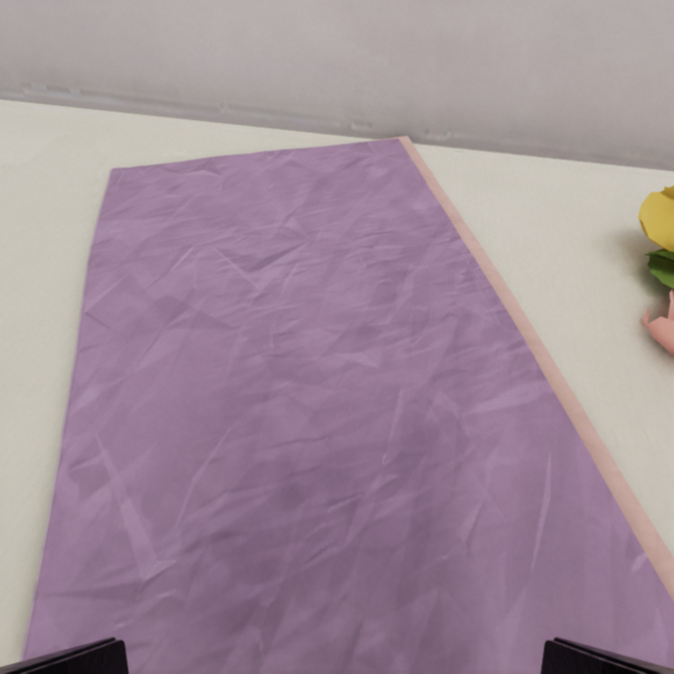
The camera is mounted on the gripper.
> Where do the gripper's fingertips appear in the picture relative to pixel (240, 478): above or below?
The gripper's fingertips appear below pixel (240, 478) in the picture.
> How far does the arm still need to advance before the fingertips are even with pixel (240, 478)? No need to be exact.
Approximately 8 cm.
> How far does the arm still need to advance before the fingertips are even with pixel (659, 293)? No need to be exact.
Approximately 17 cm.
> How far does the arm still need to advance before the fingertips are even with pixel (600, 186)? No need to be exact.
Approximately 26 cm.
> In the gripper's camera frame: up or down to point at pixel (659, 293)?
Direction: up.
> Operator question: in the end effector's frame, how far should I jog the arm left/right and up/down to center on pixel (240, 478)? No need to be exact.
Go 4 cm left and 2 cm down.
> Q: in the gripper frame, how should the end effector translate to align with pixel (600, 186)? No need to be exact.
Shift 22 cm right and 13 cm up.
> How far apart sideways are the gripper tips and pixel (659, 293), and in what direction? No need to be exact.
Should be 20 cm right.
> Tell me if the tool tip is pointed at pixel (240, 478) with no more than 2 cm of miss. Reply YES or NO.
NO
